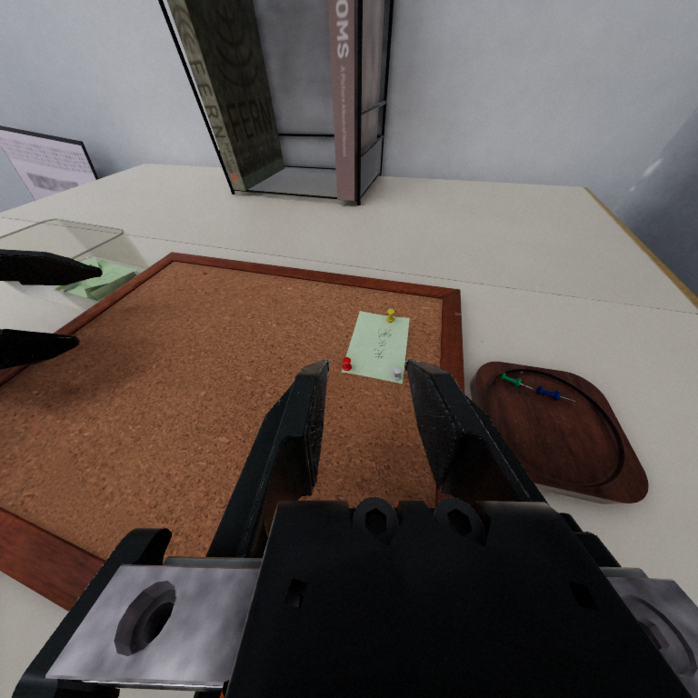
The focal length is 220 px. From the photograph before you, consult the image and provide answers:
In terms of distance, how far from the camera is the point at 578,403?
6.49 inches

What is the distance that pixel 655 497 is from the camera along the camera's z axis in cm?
13.8

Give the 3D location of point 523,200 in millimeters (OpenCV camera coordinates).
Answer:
(341, -290, 427)

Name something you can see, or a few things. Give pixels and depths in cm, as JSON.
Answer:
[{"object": "black framed shelf", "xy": [368, 157], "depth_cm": 43.1}, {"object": "dark green book", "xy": [234, 61], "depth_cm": 39.5}, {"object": "green note", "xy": [389, 345], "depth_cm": 19.9}, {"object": "dusty pink book", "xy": [342, 56], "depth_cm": 30.4}]

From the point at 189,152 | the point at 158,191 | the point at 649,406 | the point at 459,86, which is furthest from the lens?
the point at 189,152

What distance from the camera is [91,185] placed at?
22.91 inches

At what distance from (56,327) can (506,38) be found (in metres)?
0.78

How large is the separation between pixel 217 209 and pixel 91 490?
1.650ft

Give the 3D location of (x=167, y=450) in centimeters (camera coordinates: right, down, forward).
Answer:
(-12.6, 7.0, 15.2)

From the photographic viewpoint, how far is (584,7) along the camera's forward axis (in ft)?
1.08

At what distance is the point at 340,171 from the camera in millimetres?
397

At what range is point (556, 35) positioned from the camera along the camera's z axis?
1.153ft

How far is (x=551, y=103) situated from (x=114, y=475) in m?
0.79

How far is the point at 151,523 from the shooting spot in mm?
127

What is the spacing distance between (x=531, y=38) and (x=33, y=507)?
0.81m

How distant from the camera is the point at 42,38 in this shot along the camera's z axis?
0.54 metres

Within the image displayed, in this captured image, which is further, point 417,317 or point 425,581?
point 417,317

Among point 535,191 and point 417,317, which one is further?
point 535,191
